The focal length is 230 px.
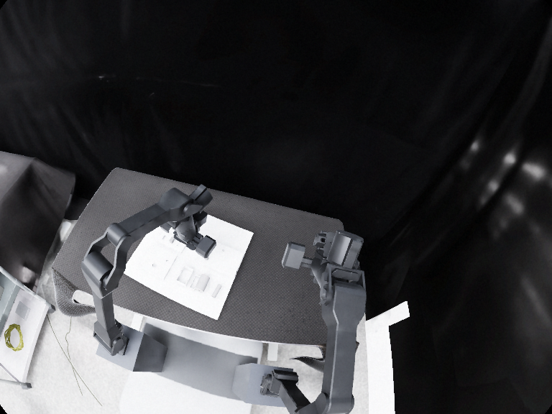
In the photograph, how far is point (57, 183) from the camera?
1129 mm

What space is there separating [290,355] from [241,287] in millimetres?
921

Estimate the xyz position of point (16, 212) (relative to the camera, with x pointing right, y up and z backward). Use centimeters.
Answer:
(-155.7, -3.2, -77.2)

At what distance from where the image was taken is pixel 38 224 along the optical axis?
3.281 feet

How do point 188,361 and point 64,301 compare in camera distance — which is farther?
point 188,361

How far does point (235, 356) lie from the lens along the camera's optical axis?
102.4cm

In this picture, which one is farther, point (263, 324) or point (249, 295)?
point (249, 295)

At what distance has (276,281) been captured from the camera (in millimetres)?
842

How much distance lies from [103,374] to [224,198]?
137.1cm

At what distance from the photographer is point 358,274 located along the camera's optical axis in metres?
0.398

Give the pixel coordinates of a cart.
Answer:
(37,318)

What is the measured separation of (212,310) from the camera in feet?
2.311

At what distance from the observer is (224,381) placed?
92.1cm

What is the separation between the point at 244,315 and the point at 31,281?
5.270 ft

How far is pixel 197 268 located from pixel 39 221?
1.352m

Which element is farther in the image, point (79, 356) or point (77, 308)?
point (79, 356)

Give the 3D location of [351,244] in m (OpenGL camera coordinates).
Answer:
(0.134, -0.066, -0.396)

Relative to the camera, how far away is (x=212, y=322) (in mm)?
682
